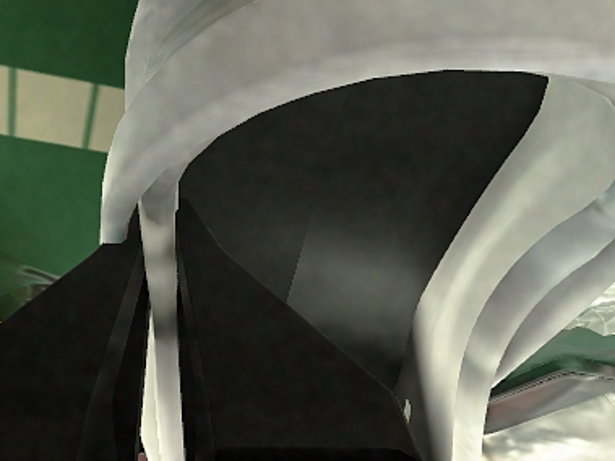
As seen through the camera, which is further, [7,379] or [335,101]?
[335,101]

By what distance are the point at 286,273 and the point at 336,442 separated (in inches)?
4.35

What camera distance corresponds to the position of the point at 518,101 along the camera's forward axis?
11.0 cm

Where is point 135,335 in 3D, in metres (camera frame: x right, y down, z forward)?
(-0.037, 0.021, 0.103)

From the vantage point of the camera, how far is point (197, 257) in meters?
0.085

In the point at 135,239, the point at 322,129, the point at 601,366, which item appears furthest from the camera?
the point at 601,366

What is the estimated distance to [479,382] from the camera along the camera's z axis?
14.0 centimetres

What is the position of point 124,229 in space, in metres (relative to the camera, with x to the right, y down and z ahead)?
(-0.032, 0.000, 0.084)

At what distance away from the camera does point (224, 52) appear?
2.44 inches

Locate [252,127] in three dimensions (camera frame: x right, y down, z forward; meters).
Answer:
(-0.013, -0.023, 0.110)

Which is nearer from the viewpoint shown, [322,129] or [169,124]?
[169,124]

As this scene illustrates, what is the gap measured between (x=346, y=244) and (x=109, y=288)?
0.291ft

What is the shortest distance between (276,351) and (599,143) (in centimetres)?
6.3

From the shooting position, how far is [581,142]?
0.323ft

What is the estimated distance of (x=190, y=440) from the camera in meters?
0.098

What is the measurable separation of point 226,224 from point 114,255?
0.192ft

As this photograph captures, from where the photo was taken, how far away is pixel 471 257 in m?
0.135

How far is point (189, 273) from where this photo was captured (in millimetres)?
78

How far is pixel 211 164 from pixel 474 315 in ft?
0.229

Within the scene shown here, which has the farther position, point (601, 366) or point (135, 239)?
point (601, 366)

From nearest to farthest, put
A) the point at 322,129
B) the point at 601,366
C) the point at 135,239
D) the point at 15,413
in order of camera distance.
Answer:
the point at 15,413 → the point at 135,239 → the point at 322,129 → the point at 601,366

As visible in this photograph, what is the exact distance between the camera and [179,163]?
6.9 centimetres

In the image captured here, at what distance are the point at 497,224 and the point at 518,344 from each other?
0.103 ft
